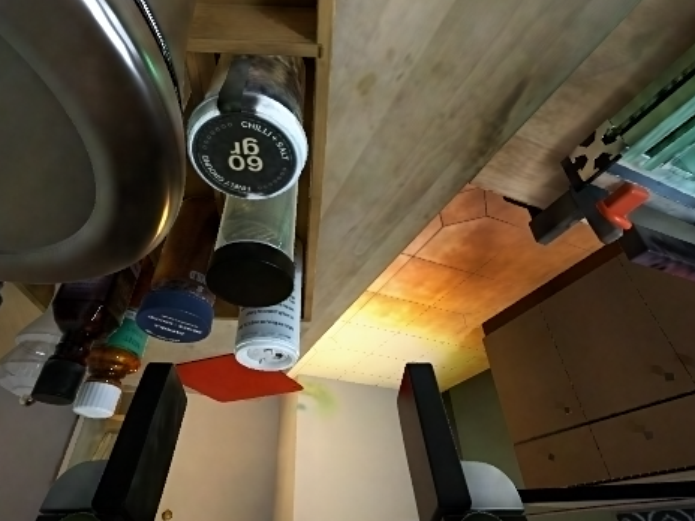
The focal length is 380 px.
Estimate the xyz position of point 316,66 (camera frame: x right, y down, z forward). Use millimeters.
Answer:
(-16, -93, 183)

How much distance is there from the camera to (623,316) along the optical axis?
5.594 ft

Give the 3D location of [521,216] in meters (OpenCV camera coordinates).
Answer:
(0.732, -0.189, 1.708)

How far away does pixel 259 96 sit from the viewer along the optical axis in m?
0.156

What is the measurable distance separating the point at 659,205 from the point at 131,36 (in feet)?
1.486

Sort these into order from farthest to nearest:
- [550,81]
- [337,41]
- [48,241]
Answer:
[550,81]
[337,41]
[48,241]

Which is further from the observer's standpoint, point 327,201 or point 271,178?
point 327,201

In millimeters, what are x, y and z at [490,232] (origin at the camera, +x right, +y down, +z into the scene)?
(629, -125, 1785)

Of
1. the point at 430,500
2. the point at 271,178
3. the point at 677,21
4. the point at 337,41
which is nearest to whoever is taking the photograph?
the point at 430,500

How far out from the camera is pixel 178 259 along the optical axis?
25.9 cm

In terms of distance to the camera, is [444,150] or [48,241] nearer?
[48,241]

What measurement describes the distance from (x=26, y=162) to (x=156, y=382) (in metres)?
0.073

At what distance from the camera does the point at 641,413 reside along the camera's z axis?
5.137 ft

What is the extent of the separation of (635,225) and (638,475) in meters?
1.586

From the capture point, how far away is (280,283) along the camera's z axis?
0.708 ft

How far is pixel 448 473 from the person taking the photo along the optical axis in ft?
0.290

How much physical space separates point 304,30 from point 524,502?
0.774 meters

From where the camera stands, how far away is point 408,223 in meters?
0.354

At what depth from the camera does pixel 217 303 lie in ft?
1.246

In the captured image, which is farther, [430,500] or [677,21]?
[677,21]

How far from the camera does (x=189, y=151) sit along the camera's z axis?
16.7cm

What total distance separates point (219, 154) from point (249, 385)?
0.576 m

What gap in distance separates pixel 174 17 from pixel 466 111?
0.805 ft
